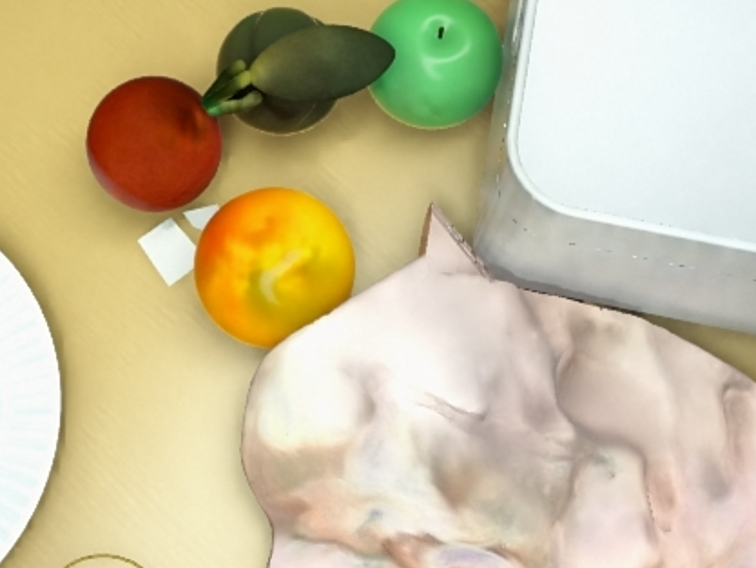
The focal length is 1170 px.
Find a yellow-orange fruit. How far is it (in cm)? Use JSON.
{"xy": [300, 280], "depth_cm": 58.0}
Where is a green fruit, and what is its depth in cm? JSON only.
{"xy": [463, 48], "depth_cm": 60.3}
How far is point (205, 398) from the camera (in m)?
0.62
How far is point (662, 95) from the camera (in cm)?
66.6
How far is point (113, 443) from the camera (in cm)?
61.7
